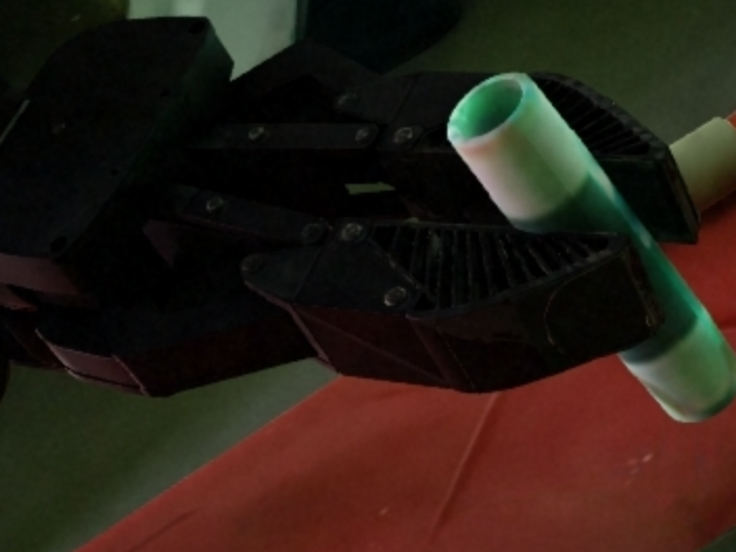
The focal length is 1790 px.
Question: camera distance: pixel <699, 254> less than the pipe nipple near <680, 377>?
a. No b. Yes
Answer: a.

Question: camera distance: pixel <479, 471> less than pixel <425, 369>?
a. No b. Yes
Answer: a.

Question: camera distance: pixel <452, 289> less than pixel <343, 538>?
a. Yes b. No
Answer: a.

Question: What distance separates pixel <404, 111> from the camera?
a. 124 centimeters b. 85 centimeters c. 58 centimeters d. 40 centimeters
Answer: d.

